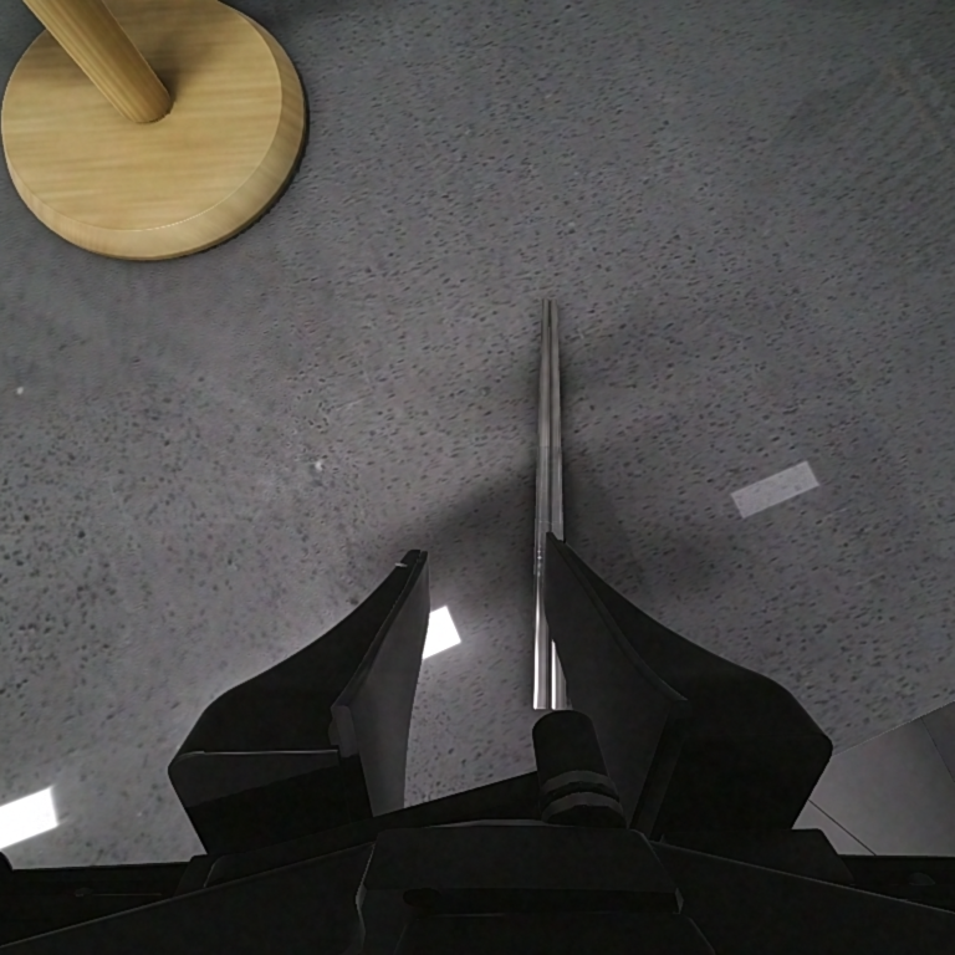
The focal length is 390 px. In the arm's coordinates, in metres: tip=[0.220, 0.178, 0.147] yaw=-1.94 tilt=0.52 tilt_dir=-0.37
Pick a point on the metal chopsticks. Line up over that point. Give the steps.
Metal chopsticks: pixel (550, 489)
Spot straight below the gripper: (482, 553)
Offset right in the image ≈ 0.032 m
Offset up in the image ≈ 0.028 m
Image right, in the arm's axes = (cos(yaw), sin(yaw)) = (cos(-1.94), sin(-1.94)) = (-0.361, -0.933)
Image up, in the arm's axes = (-sin(yaw), cos(yaw)) = (0.933, -0.361)
Move = offset right * image right + offset up * image up = 0.032 * (-0.361, -0.933) + 0.028 * (0.933, -0.361) = (0.015, -0.040) m
New position = tip + move = (0.220, 0.178) + (0.015, -0.040) = (0.235, 0.138) m
Length of the move = sqrt(0.015^2 + (-0.040)^2) = 0.043 m
Lined up already (within 0.02 m)? 0.043 >= 0.02, so no
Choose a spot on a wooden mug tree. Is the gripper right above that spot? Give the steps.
Wooden mug tree: pixel (193, 98)
Spot straight below the gripper: (482, 553)
Offset right in the image ≈ -0.140 m
Offset up in the image ≈ 0.226 m
Image right, in the arm's axes = (cos(yaw), sin(yaw)) = (cos(-1.94), sin(-1.94)) = (-0.361, -0.933)
Image up, in the arm's axes = (-sin(yaw), cos(yaw)) = (0.933, -0.361)
Move = offset right * image right + offset up * image up = -0.140 * (-0.361, -0.933) + 0.226 * (0.933, -0.361) = (0.261, 0.049) m
New position = tip + move = (0.220, 0.178) + (0.261, 0.049) = (0.481, 0.227) m
Length of the move = sqrt(0.261^2 + 0.049^2) = 0.266 m
Lined up (within 0.02 m)? 0.266 >= 0.02, so no
